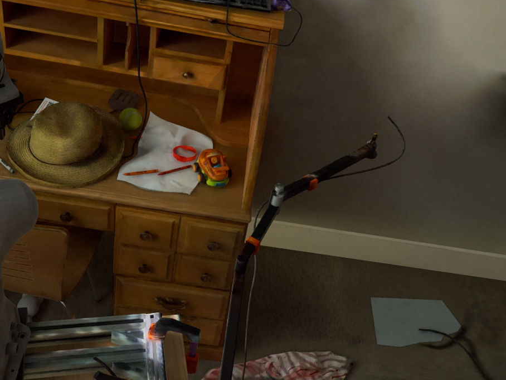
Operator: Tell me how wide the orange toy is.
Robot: 0.10m
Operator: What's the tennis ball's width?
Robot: 0.06m
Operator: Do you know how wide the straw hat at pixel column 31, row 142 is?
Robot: 0.31m
